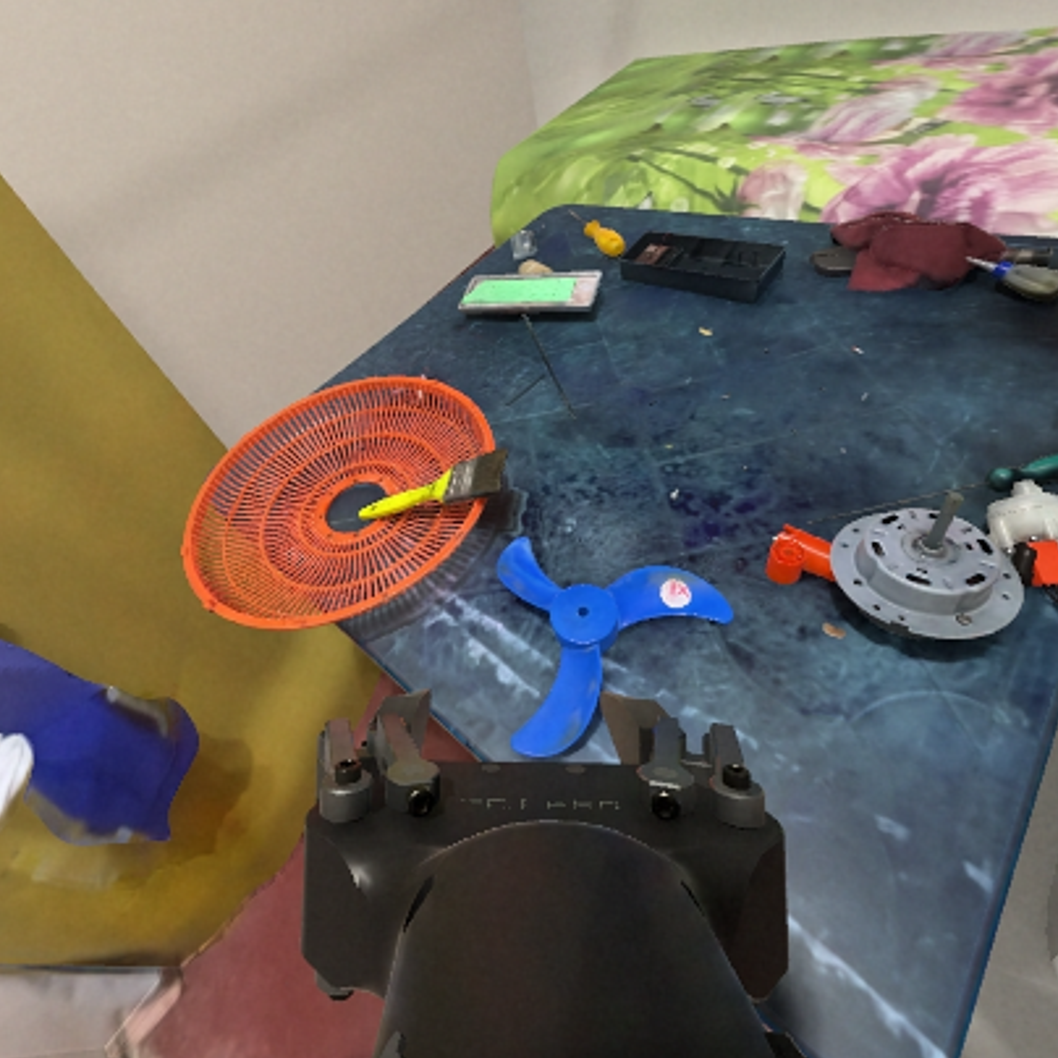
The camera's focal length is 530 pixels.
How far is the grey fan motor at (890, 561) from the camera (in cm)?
33.5
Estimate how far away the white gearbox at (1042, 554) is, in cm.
34.5
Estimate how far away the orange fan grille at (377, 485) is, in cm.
50.5
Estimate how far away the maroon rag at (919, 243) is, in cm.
53.7
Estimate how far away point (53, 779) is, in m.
0.60
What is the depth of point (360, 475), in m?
0.60
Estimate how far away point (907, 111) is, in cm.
111.3
